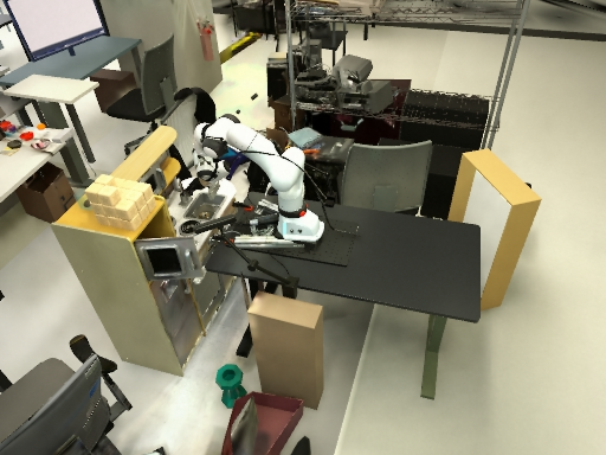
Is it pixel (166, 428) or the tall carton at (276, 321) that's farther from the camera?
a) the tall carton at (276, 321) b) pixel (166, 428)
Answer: b) pixel (166, 428)
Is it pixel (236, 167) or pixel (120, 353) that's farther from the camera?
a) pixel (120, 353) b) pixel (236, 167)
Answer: b) pixel (236, 167)
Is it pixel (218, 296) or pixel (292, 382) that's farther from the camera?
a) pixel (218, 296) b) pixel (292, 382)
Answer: a) pixel (218, 296)
